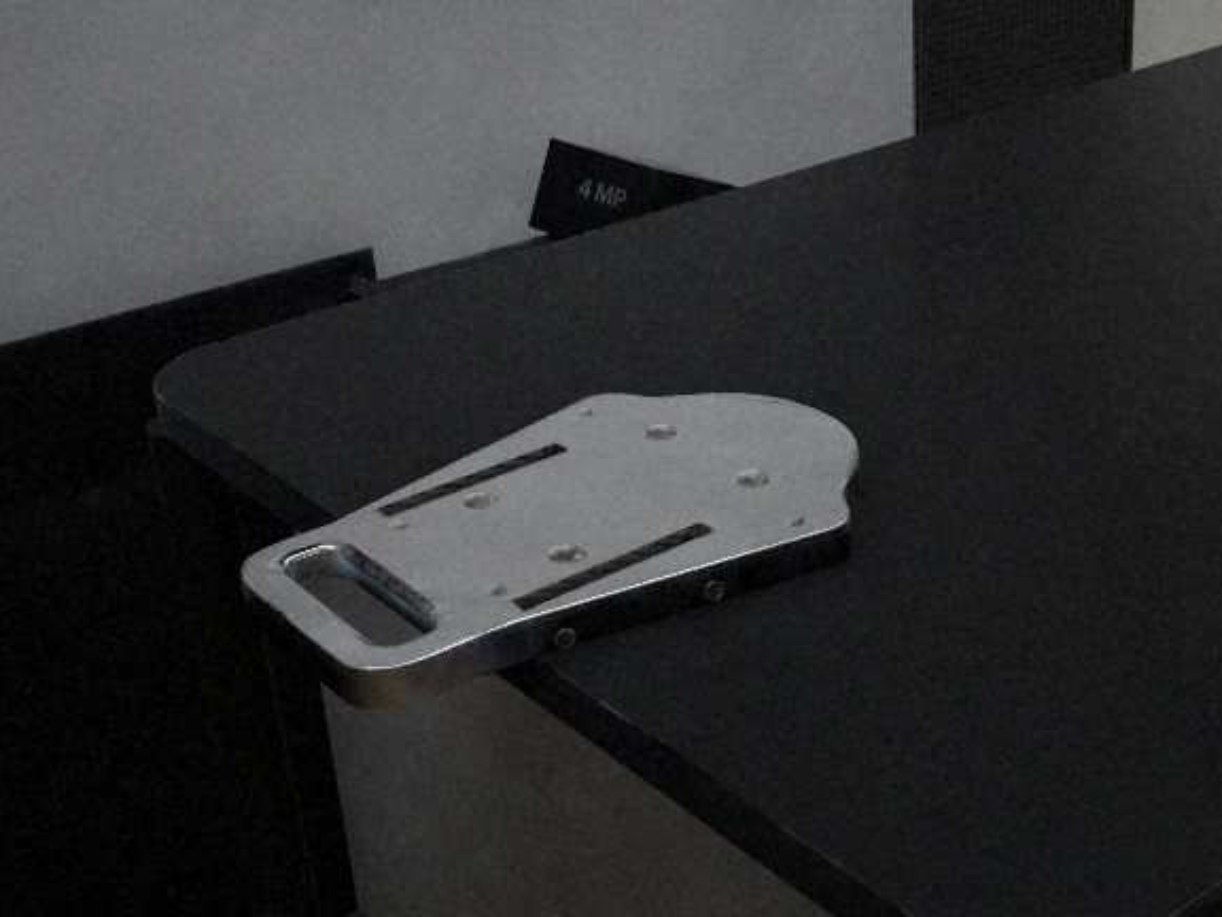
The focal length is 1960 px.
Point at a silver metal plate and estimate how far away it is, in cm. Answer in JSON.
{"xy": [584, 561], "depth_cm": 82.8}
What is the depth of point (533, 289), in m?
1.17
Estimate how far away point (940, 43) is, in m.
1.97
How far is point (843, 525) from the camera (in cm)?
85.0
